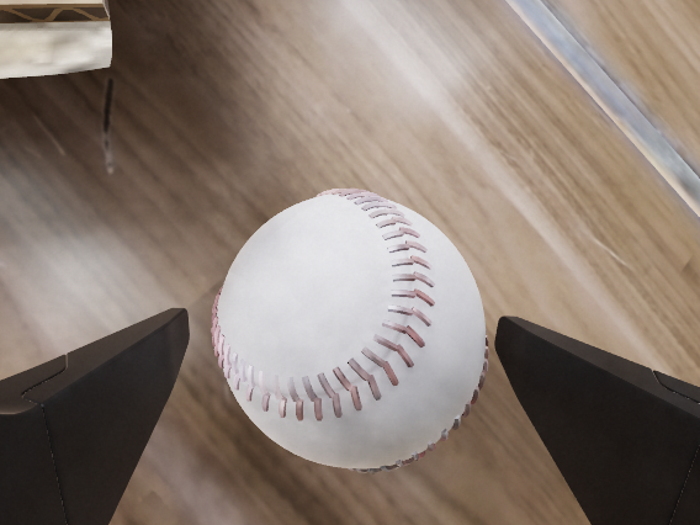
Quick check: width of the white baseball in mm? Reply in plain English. Maybe 63 millimeters.
